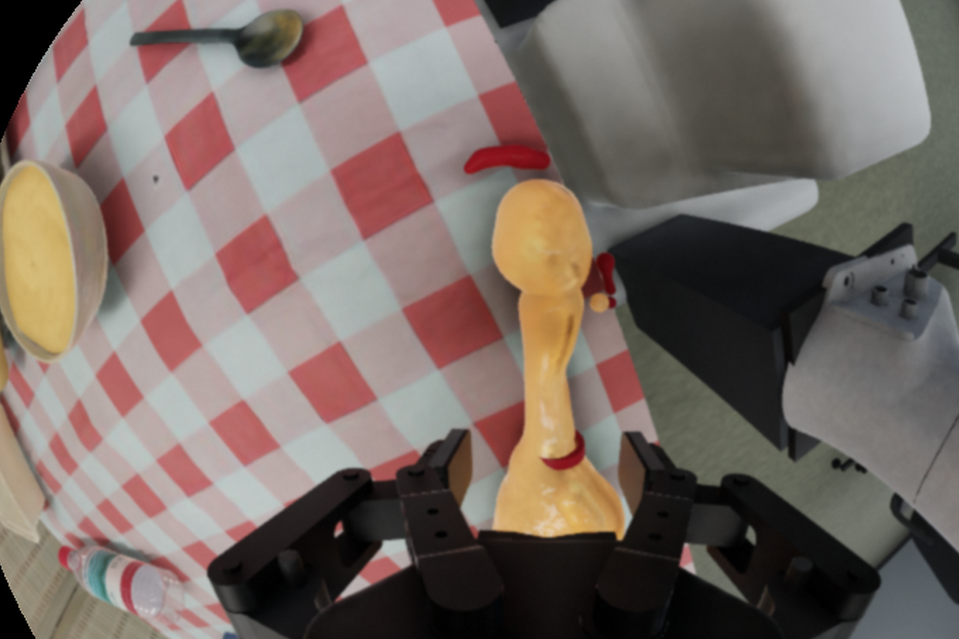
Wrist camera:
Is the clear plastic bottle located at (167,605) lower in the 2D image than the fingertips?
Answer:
Yes.
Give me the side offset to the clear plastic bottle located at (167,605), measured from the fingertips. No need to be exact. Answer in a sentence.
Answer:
The lateral move that lines the hand up with the clear plastic bottle located at (167,605) is 37 cm left.
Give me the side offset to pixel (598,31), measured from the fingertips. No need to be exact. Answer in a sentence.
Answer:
The lateral move that lines the hand up with pixel (598,31) is 5 cm right.
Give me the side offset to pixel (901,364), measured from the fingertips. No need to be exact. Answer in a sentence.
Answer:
The lateral move that lines the hand up with pixel (901,364) is 24 cm right.
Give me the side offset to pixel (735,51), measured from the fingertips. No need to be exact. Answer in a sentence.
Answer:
The lateral move that lines the hand up with pixel (735,51) is 14 cm right.
